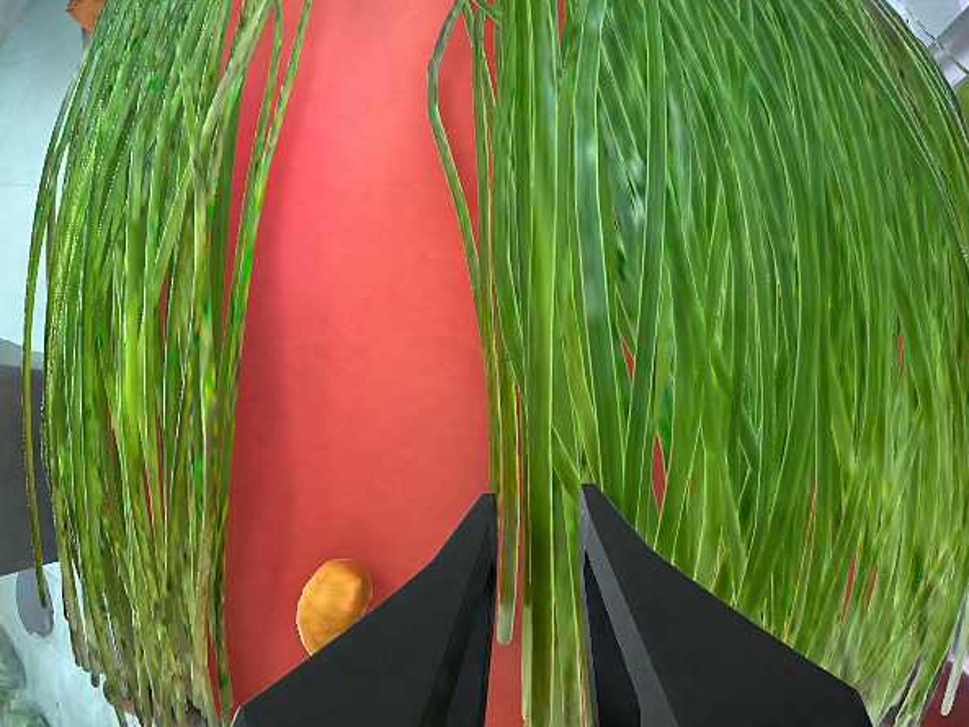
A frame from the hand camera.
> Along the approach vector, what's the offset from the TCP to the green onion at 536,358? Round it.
2 cm in the pointing direction.
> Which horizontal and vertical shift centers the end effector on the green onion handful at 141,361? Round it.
13 cm to the left and 2 cm up should do it.
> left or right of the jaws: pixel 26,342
left
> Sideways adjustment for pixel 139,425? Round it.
Best guess: 13 cm to the left.
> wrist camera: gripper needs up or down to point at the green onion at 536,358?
Nudge it up.
